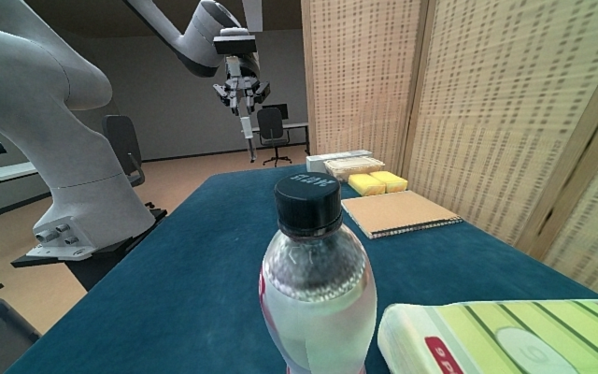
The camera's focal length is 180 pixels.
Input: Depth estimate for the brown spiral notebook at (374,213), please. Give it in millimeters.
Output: About 406 mm.
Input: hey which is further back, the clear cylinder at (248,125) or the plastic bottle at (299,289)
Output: I'd go with the clear cylinder.
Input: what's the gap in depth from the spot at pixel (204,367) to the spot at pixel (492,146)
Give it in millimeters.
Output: About 410 mm further away.
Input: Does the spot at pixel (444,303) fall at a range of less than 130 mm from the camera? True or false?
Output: False.
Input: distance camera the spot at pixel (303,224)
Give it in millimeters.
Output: It's 70 mm away.
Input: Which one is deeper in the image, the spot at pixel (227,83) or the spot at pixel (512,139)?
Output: The spot at pixel (512,139), it's more distant.
